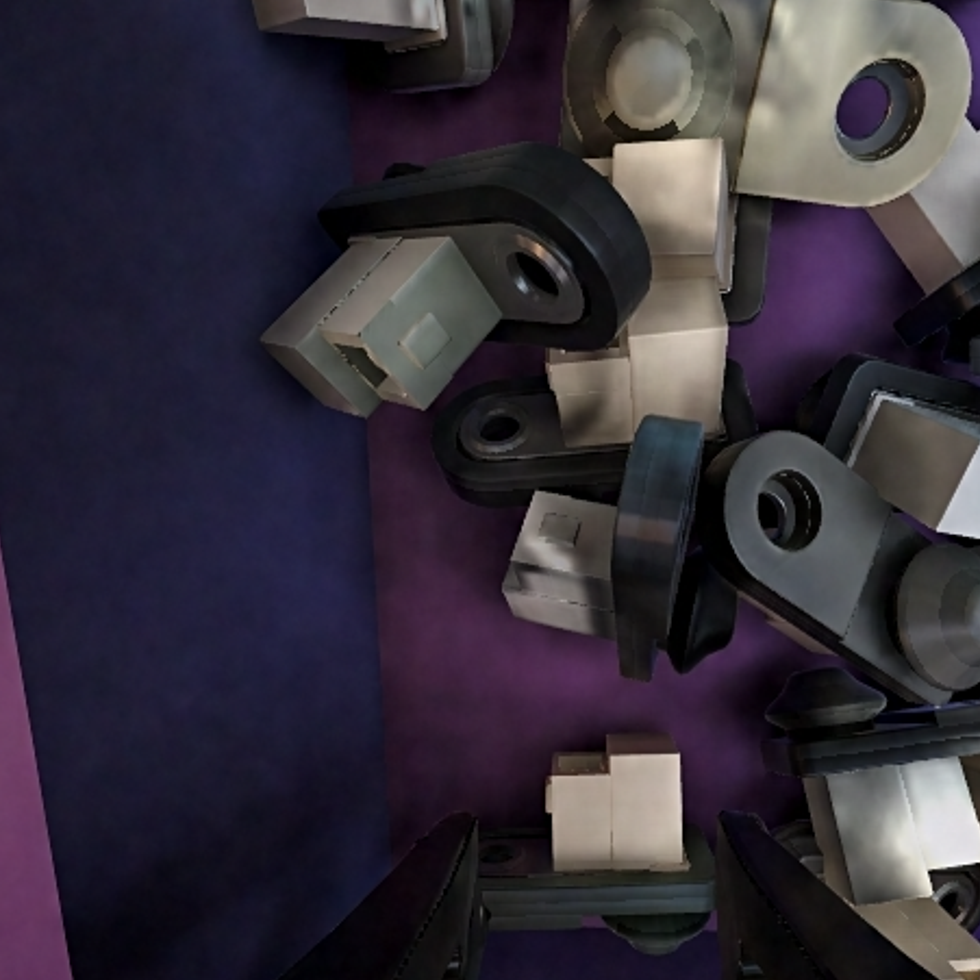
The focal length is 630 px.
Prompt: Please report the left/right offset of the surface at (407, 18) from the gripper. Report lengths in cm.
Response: left by 2.3

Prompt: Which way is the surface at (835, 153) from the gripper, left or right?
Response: right

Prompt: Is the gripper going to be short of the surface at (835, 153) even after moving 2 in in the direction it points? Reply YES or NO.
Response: NO.

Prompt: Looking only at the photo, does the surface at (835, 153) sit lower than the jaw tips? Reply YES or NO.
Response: NO.

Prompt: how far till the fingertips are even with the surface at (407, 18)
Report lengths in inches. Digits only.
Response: 0.8

